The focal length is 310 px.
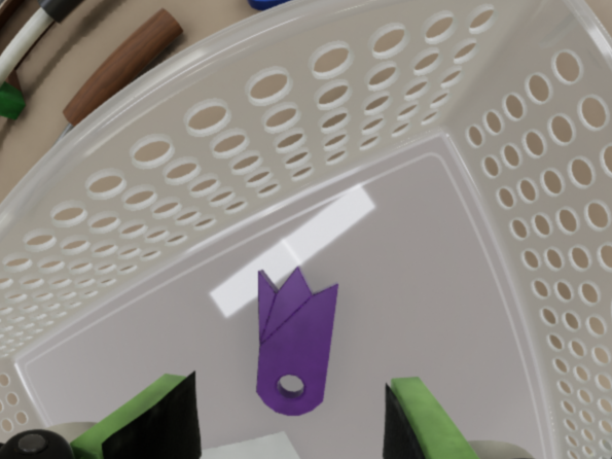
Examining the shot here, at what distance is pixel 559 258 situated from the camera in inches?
4.07

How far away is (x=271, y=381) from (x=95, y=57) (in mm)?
185

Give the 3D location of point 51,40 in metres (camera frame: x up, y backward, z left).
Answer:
(0.129, -0.135, 0.174)

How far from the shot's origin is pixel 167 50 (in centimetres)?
12.4

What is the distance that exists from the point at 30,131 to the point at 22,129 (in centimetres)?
1.2

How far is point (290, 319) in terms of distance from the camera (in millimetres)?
100

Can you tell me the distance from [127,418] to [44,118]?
17.7 centimetres

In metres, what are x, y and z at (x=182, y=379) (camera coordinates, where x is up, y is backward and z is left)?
(-0.034, -0.062, 0.029)

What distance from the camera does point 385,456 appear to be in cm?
5.8

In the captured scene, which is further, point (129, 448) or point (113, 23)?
point (113, 23)

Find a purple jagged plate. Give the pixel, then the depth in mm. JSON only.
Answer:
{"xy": [307, 332], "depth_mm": 99}

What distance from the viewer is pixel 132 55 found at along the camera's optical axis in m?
0.109

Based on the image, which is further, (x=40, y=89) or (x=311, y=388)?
(x=40, y=89)

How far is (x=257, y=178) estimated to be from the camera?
0.378 ft

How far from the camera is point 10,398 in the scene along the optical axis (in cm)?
12.0

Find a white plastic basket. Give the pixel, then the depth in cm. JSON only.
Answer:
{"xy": [417, 211], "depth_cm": 10.7}

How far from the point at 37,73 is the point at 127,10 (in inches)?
2.98

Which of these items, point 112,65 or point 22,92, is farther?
point 22,92

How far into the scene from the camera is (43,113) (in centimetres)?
12.9
